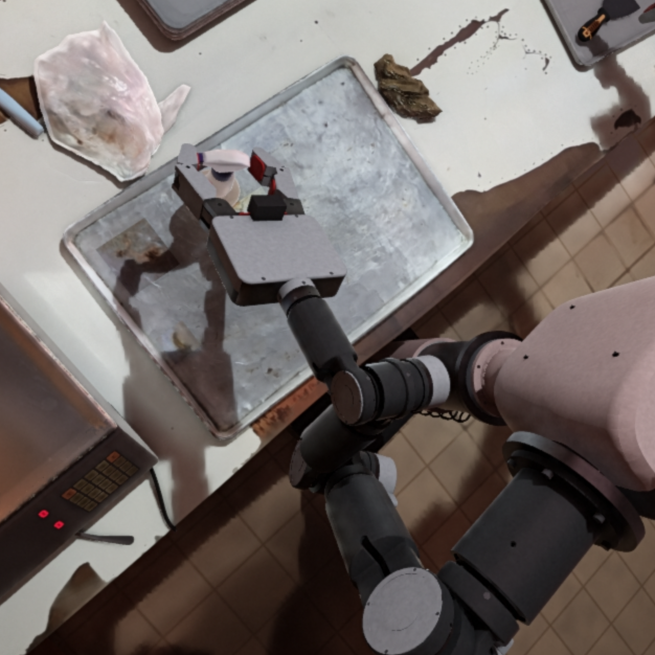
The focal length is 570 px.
Depth comparison of the black scraper spatula seen at (614, 9) and the brown crumpled cloth seen at (398, 90): the farther is the black scraper spatula.
The straight-line distance between the brown crumpled cloth seen at (398, 90) and the light blue handled knife seen at (1, 98) is 2 ft.
Seen from the camera, of pixel (44, 357) and the light blue handled knife seen at (1, 98) the further one is the light blue handled knife seen at (1, 98).
Looking through the camera, pixel (288, 642) is about 6 ft away.
As for pixel (223, 563) and pixel (127, 198), the farther away is pixel (223, 563).
The distance between the camera and pixel (63, 646) comes out to 6 ft.
